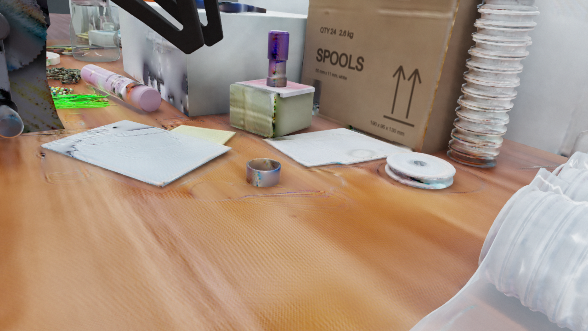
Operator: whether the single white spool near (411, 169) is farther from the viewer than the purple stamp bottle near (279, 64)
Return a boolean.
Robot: false
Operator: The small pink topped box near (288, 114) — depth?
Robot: 0.391 metres
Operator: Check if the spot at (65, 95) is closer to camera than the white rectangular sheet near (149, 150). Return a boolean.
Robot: false
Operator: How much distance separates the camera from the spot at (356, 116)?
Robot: 0.429 metres
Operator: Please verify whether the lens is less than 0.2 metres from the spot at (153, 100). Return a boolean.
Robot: false
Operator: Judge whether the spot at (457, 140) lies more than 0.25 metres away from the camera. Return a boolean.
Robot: true
